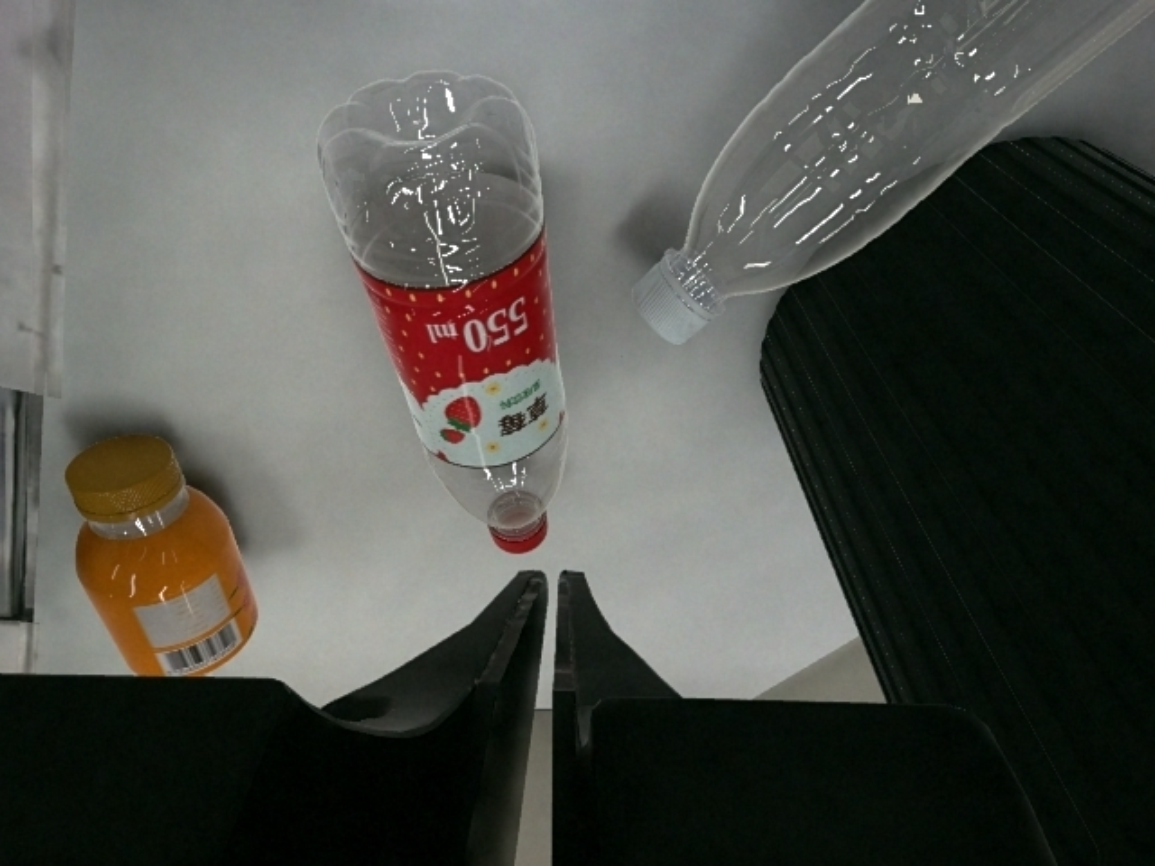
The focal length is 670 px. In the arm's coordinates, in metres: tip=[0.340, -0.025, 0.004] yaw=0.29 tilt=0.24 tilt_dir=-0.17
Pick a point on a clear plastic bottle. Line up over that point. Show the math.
Clear plastic bottle: at (464, 356)
Going straight down, the gripper lands at: (498, 276)
Offset right in the image ≈ -0.014 m
Offset up in the image ≈ -0.028 m
Image right, in the arm's axes = (cos(yaw), sin(yaw)) = (cos(0.29), sin(0.29)) = (0.958, 0.286)
Image up, in the arm's axes = (-sin(yaw), cos(yaw)) = (-0.286, 0.958)
Move = offset right × image right + offset up × image up = -0.014 × (0.958, 0.286) + (-0.028) × (-0.286, 0.958) = (-0.005, -0.031) m
New position = tip + move = (0.340, -0.025) + (-0.005, -0.031) = (0.335, -0.056) m
Length of the move = √((-0.005)² + (-0.031)²) = 0.031 m
Lined up already (within 0.02 m)? 0.031 ≥ 0.02, so no
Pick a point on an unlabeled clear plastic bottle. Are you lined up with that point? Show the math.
Unlabeled clear plastic bottle: at (905, 101)
Going straight down, the gripper lands at: (498, 276)
Offset right in the image ≈ 0.121 m
Offset up in the image ≈ 0.037 m
Image right, in the arm's axes = (cos(yaw), sin(yaw)) = (cos(0.29), sin(0.29)) = (0.958, 0.286)
Image up, in the arm's axes = (-sin(yaw), cos(yaw)) = (-0.286, 0.958)
Move = offset right × image right + offset up × image up = 0.121 × (0.958, 0.286) + 0.037 × (-0.286, 0.958) = (0.105, 0.070) m
New position = tip + move = (0.340, -0.025) + (0.105, 0.070) = (0.445, 0.045) m
Length of the move = √(0.105² + 0.070²) = 0.126 m
Lined up (within 0.02 m)? 0.126 ≥ 0.02, so no
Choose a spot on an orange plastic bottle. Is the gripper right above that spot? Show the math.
Orange plastic bottle: at (141, 583)
Going straight down, the gripper lands at: (498, 276)
Offset right in the image ≈ -0.169 m
Offset up in the image ≈ -0.140 m
Image right, in the arm's axes = (cos(yaw), sin(yaw)) = (cos(0.29), sin(0.29)) = (0.958, 0.286)
Image up, in the arm's axes = (-sin(yaw), cos(yaw)) = (-0.286, 0.958)
Move = offset right × image right + offset up × image up = -0.169 × (0.958, 0.286) + (-0.140) × (-0.286, 0.958) = (-0.122, -0.182) m
New position = tip + move = (0.340, -0.025) + (-0.122, -0.182) = (0.218, -0.207) m
Length of the move = √((-0.122)² + (-0.182)²) = 0.219 m
Lined up (within 0.02 m)? 0.219 ≥ 0.02, so no
